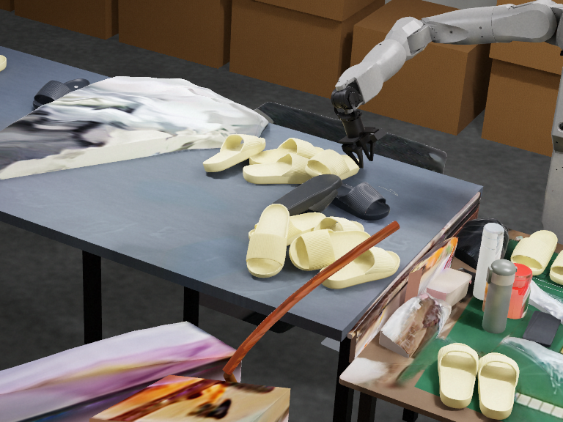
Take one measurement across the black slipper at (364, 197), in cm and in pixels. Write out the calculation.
Actual size ~ 10.7 cm
Edges: (355, 216), (370, 185)
Apparent size = sqrt((370 - 355)**2 + (216 - 185)**2) = 34 px
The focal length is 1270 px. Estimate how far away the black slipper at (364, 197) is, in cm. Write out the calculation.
Depth = focal length * actual size / apparent size = 1270 * 10.7 / 34 = 399.7 cm
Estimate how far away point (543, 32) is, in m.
3.86
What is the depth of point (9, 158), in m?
3.91
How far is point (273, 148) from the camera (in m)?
4.21
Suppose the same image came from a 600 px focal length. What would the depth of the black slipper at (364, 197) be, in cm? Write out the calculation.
Depth = focal length * actual size / apparent size = 600 * 10.7 / 34 = 188.8 cm
